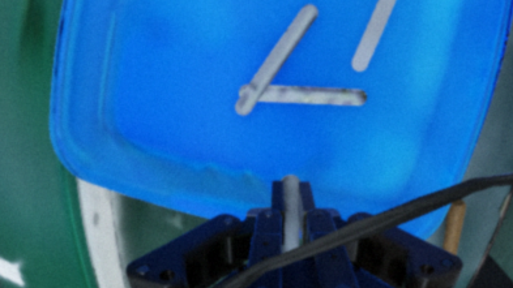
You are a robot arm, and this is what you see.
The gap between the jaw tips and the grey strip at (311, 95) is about 3 inches.
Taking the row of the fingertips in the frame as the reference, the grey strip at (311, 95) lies above it.
